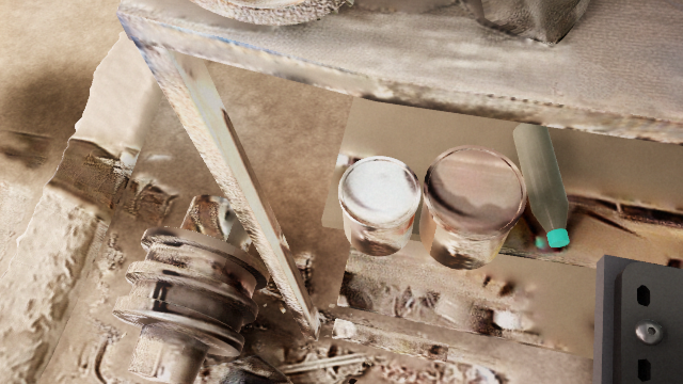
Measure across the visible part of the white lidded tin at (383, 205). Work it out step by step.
Real size ≈ 8.1 cm
Endpoints: (342, 212), (420, 199)
Size in pixels = √((420 - 342)² + (212 - 199)²) = 79 px
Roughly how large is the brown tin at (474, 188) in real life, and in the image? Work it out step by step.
Real size ≈ 13.9 cm
Endpoints: (467, 269), (479, 145)
Size in pixels = √((479 - 467)² + (269 - 145)²) = 125 px
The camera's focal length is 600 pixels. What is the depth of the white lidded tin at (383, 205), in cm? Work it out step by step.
Distance = focal length · real size / size in pixels = 600 · 8.1 / 79 = 61.5 cm
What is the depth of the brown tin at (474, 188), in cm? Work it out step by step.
Distance = focal length · real size / size in pixels = 600 · 13.9 / 125 = 66.7 cm
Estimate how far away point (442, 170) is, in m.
0.622
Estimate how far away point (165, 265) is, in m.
1.005
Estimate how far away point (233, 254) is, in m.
1.037
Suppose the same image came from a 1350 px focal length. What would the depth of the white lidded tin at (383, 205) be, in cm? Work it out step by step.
Distance = focal length · real size / size in pixels = 1350 · 8.1 / 79 = 138.4 cm
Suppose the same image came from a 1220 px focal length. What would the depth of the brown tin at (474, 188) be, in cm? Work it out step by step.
Distance = focal length · real size / size in pixels = 1220 · 13.9 / 125 = 135.7 cm
